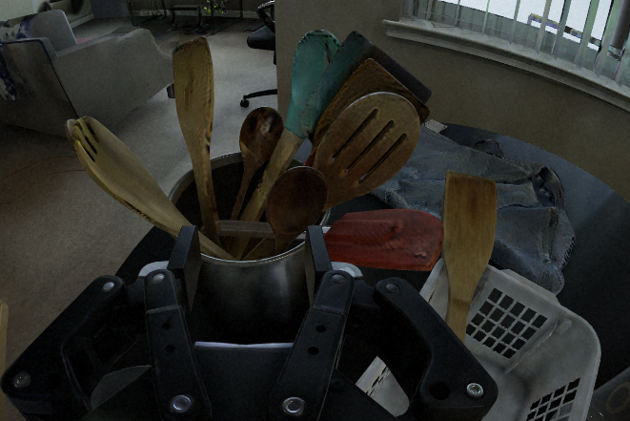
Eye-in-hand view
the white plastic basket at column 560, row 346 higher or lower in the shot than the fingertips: Lower
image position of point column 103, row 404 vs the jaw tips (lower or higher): Lower
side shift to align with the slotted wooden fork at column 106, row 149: Left: 0.10m
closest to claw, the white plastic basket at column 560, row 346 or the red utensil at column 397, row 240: The red utensil
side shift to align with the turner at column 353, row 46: Right: 0.07m
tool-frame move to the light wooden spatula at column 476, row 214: Right: 0.20m / down: 0.05m / forward: 0.12m
